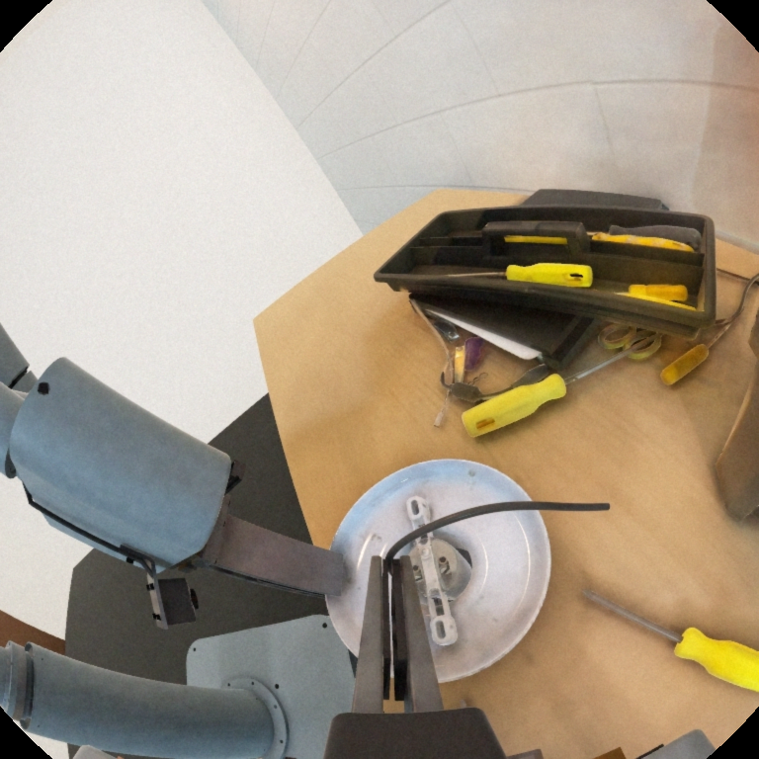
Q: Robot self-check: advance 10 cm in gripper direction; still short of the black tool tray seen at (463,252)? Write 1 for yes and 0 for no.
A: 1
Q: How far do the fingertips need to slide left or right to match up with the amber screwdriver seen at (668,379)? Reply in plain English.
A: Should be 22.3 cm right.
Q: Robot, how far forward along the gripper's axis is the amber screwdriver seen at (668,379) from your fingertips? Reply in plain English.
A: Roughly 8.9 cm.
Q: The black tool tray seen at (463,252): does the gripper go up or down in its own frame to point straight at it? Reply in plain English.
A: Move up.
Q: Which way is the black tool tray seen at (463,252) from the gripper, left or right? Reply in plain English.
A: My answer: right.
